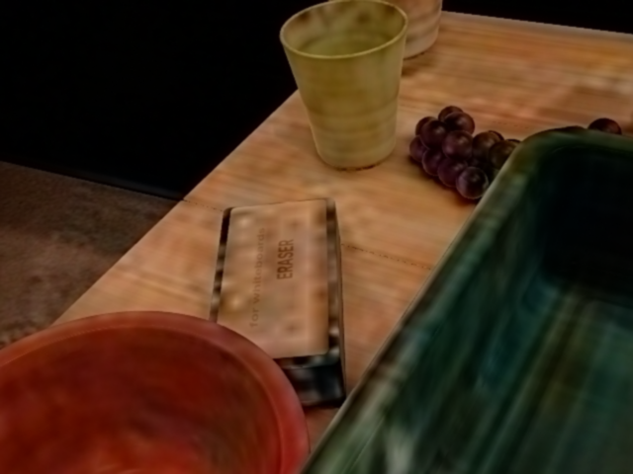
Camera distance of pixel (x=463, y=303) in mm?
335 millimetres.
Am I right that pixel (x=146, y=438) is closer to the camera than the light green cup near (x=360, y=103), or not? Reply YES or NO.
YES.
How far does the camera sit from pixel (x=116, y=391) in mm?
356 millimetres.
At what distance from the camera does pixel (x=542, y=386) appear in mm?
373 millimetres.
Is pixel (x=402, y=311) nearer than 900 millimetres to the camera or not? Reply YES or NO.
YES.
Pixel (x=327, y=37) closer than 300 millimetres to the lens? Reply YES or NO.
NO.
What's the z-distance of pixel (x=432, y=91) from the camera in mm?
590 millimetres.
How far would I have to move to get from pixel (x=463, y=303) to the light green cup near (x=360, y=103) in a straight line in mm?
190 millimetres.
